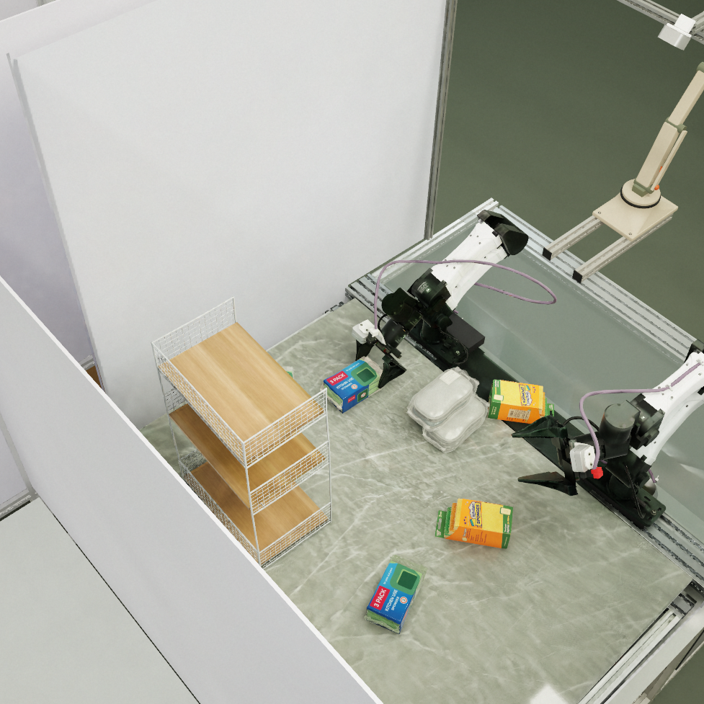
[request] Of the two, the shelf at 233,428 and the cleaning sponge pack at 486,529, which one is farther back? Format: JSON
[reply] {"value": "cleaning sponge pack"}
[request] In this picture, how far from the camera is the grey wrapped pack at 442,439, in feet? Format: JSON
[reply] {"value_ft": 7.2}
[request] Checking: how far is the surface at 161,233 from the shelf at 233,428, in feet? Format: JSON
[reply] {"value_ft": 1.6}
[request] If you measured straight from the cleaning sponge pack at 486,529 to the grey wrapped pack at 442,439 with a ruler, what would you get, in feet? Format: JSON
[reply] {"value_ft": 0.8}
[request] Along the viewing direction, how far away is the surface at 617,446, in feet? Format: JSON
[reply] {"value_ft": 6.0}
